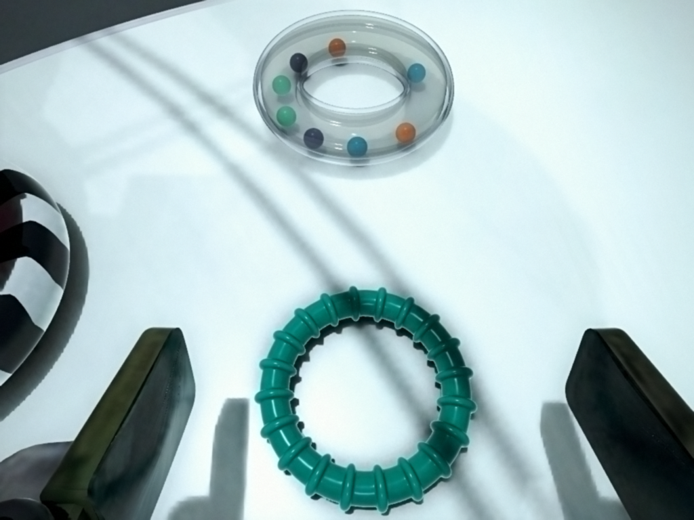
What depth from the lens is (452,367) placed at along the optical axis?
124 millimetres

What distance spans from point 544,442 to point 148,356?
0.360 feet

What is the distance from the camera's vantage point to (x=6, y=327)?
0.118m

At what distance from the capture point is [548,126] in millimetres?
188

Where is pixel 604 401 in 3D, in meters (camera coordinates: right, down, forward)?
(0.050, 0.028, 0.084)

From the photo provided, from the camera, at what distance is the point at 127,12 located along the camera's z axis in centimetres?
132.0

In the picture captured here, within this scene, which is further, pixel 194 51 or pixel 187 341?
pixel 194 51

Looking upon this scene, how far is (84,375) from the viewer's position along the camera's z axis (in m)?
0.132

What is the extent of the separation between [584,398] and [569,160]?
0.120m

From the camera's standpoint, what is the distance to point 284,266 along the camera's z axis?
0.499ft

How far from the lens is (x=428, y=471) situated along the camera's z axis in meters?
0.111

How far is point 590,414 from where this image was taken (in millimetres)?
89

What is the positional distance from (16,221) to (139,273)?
0.038 meters

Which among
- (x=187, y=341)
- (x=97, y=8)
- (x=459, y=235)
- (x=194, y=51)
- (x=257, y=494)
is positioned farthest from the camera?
(x=97, y=8)

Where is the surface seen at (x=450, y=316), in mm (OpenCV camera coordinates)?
(34, 19, 144)

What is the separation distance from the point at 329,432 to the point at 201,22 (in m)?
0.208

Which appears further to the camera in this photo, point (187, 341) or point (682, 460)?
point (187, 341)

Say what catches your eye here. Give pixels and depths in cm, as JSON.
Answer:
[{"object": "clear ring", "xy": [425, 57], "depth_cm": 17.5}, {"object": "green toy", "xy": [333, 488], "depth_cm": 10.9}]
